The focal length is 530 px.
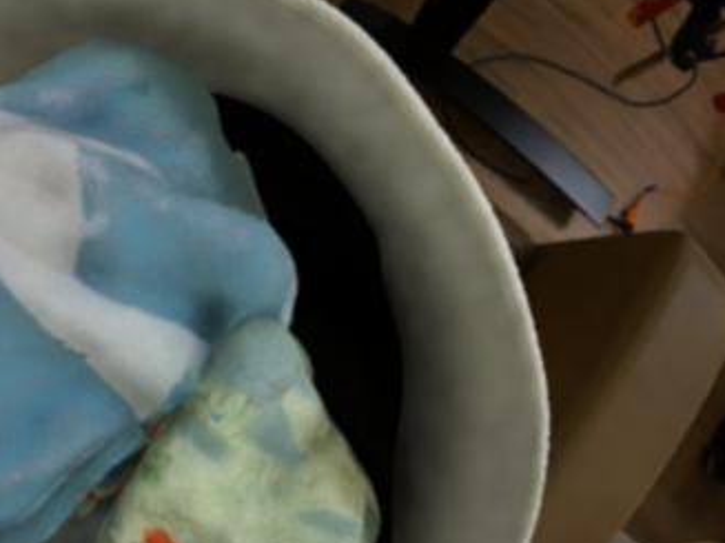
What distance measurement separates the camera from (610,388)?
0.336 m

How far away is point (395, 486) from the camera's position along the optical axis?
1.128 feet

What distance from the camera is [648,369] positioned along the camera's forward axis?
0.339m

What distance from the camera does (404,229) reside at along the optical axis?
0.290 meters

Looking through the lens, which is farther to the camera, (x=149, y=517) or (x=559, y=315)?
(x=559, y=315)

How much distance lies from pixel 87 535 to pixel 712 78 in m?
1.657

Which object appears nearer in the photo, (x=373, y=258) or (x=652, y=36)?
(x=373, y=258)

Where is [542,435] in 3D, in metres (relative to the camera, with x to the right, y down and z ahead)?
(0.076, 0.064, 0.203)

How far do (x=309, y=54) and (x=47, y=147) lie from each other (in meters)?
0.116

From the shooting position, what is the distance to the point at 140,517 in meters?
0.184

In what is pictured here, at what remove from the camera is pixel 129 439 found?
20.2cm

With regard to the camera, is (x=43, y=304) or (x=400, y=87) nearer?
(x=43, y=304)

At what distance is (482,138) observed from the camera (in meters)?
1.065

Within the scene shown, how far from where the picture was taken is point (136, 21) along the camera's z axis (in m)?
0.231

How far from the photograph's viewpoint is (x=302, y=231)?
37.0cm

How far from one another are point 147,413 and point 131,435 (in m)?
0.012

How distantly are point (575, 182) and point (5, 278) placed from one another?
40.75 inches

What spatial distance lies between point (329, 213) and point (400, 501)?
199 mm

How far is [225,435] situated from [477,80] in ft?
3.005

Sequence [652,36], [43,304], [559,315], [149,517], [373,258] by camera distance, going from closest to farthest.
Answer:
1. [43,304]
2. [149,517]
3. [373,258]
4. [559,315]
5. [652,36]

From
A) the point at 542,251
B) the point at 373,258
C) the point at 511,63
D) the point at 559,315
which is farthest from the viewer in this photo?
the point at 511,63

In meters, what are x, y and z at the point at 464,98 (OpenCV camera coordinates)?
(0.199, -0.322, 0.954)

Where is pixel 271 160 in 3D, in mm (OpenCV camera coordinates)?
(-61, -78, 361)
